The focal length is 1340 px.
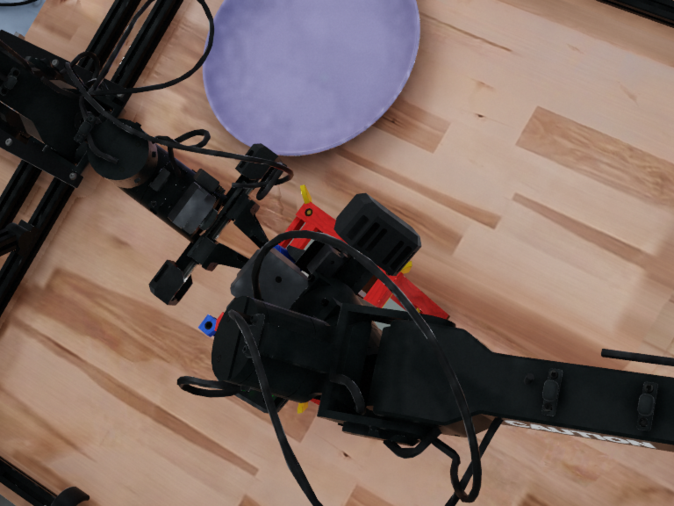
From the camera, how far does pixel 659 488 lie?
1215mm

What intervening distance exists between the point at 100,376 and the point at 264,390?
0.733 m

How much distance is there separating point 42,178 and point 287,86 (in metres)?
0.320

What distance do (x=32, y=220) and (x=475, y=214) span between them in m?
0.520

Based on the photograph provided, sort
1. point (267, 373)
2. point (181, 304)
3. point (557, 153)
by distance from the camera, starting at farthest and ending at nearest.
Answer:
point (181, 304)
point (557, 153)
point (267, 373)

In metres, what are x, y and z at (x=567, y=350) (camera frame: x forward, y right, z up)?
(1.283, 0.220, -0.093)

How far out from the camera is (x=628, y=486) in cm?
122.6

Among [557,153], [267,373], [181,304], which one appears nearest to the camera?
[267,373]

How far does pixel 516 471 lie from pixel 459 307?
0.173m

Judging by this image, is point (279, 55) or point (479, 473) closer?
point (479, 473)

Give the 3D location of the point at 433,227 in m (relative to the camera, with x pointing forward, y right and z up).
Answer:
(1.371, 0.099, 0.026)

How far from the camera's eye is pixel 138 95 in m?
1.555

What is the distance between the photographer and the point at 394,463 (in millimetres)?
1313

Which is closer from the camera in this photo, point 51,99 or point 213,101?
point 51,99

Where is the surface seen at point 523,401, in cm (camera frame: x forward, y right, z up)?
(80.5, 11.2, -8.9)

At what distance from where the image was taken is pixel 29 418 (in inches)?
58.29

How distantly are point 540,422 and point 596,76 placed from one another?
25.11 inches

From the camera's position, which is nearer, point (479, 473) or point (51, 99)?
point (479, 473)

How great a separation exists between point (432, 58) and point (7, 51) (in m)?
0.450

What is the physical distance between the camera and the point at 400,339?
2.752ft

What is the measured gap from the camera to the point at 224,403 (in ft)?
4.590

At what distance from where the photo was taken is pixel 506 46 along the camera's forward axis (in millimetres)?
1401

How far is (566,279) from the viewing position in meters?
1.304
